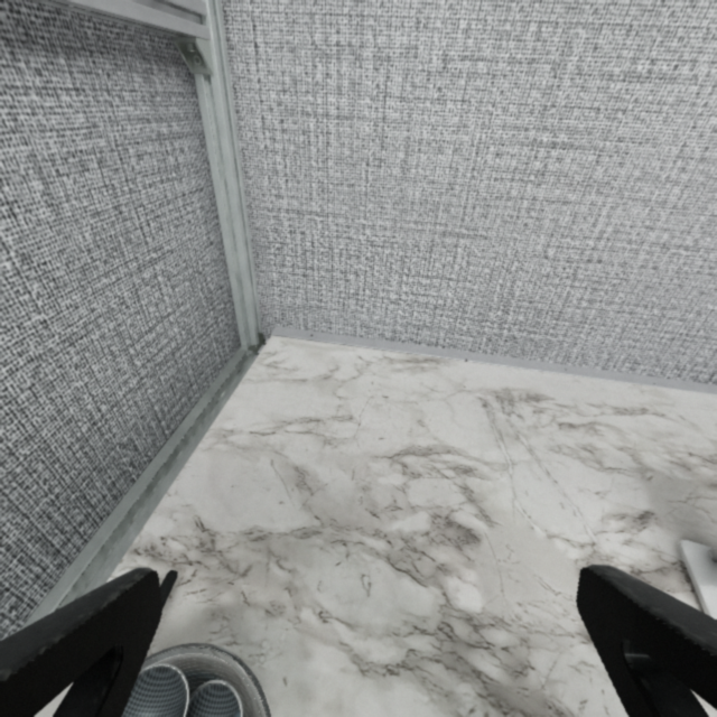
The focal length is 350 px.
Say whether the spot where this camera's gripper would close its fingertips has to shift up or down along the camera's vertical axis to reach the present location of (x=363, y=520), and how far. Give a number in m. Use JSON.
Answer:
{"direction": "down", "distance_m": 0.101}

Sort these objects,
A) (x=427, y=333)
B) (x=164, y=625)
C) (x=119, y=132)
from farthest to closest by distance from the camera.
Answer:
(x=427, y=333) → (x=119, y=132) → (x=164, y=625)

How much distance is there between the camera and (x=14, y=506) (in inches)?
11.02

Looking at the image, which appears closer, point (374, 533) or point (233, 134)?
point (374, 533)

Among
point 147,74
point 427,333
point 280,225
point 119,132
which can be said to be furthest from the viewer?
point 427,333

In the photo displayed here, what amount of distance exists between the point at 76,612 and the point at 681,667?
0.101 m

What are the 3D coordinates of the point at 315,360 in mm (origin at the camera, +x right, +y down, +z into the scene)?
(-65, 3, 536)

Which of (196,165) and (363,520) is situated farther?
(196,165)

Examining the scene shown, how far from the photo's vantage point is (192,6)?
340 mm

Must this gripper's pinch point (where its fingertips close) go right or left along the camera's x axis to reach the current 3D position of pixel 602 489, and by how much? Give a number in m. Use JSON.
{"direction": "right", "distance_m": 0.257}

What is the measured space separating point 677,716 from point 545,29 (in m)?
0.531

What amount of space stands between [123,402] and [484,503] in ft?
1.291

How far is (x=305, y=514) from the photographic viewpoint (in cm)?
33.8

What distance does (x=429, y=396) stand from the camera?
48.3cm

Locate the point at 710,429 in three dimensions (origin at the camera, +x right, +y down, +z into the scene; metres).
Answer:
(0.456, 0.092, 0.457)

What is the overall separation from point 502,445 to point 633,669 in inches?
14.68

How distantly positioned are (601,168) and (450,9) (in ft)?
0.819

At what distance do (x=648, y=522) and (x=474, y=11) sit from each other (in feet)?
1.811

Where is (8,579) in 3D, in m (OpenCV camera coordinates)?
(-0.280, 0.177, 0.283)

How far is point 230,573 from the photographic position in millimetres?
294

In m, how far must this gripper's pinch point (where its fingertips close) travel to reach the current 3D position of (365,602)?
0.244

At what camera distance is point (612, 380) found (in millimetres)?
551

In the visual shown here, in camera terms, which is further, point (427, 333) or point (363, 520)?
point (427, 333)

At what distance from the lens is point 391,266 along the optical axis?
0.545 meters

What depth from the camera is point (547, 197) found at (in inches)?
18.17

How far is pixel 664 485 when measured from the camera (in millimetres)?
384

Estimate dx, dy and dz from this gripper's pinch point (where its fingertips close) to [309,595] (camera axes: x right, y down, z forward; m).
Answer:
(-0.042, 0.137, 0.201)
